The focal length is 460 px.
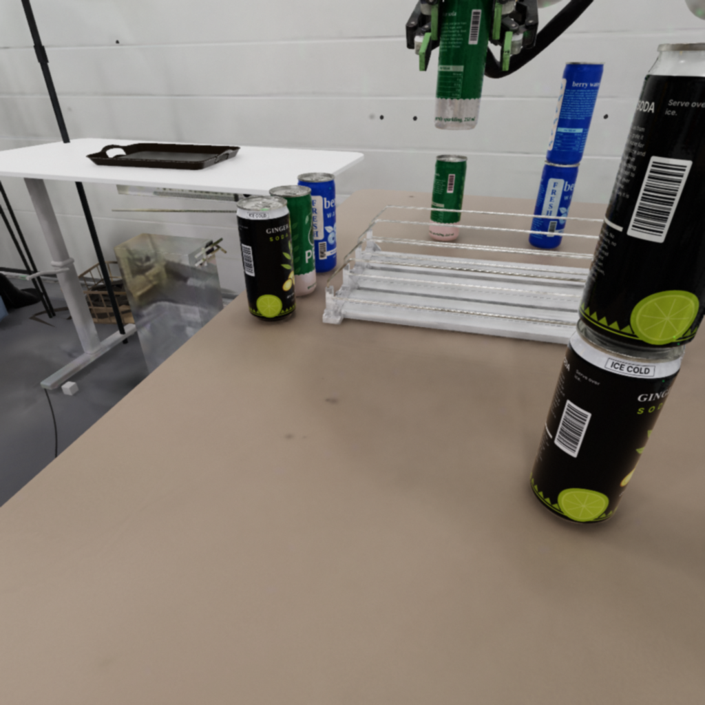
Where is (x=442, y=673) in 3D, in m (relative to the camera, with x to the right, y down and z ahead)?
(0.046, 0.164, 0.237)

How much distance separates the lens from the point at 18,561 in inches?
11.45

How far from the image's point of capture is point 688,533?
1.009 feet

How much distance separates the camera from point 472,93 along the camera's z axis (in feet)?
1.681

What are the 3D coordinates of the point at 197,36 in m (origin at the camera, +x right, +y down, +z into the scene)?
(-0.659, -1.340, 1.971)

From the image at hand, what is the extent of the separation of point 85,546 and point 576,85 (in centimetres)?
77.3

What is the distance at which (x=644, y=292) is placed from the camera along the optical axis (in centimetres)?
22.2

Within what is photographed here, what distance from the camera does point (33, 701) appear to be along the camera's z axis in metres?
0.227

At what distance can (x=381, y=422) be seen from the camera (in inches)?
15.83

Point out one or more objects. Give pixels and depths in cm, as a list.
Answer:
- white can rack (501, 286): 62.0 cm
- blue water can (565, 117): 66.7 cm
- black serving tray (162, 155): 154.1 cm
- green can (460, 58): 49.3 cm
- black can (624, 412): 25.5 cm

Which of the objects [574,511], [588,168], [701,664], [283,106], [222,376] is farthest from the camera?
[283,106]

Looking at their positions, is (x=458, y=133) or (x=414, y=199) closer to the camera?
(x=414, y=199)

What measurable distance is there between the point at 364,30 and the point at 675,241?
78.96 inches

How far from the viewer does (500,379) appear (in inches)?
17.94

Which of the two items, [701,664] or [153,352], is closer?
[701,664]

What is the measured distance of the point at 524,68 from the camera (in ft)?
5.711

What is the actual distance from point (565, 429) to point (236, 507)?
0.224 metres

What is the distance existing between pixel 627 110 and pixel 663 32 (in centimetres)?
24.4
